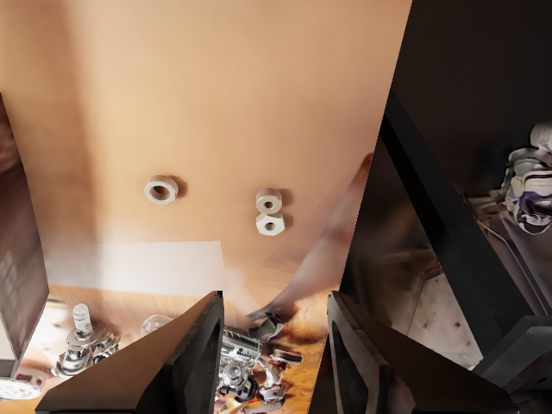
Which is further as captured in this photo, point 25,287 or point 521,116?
point 521,116

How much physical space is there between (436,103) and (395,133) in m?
0.354

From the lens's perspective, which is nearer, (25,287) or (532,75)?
(25,287)

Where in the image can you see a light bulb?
(78, 342)

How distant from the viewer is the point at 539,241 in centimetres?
110.6

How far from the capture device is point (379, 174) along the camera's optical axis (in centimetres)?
118.2

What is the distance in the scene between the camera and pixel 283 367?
0.393 m

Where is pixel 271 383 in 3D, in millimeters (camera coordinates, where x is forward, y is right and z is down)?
(388, -5, 200)

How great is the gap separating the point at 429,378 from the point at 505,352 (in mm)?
386

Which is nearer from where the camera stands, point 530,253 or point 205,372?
point 205,372

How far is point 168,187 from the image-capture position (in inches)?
8.38

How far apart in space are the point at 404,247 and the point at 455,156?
457mm

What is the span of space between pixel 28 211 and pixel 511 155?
132.6 centimetres

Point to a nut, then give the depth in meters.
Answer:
(261, 228), 0.241 meters

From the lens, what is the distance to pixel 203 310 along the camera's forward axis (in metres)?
0.119

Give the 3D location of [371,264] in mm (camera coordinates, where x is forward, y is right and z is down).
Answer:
(1515, 422, 254)

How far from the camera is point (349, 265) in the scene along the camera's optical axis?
151.7cm

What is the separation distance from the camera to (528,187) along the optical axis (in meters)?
0.965

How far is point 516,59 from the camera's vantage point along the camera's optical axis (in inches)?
36.55
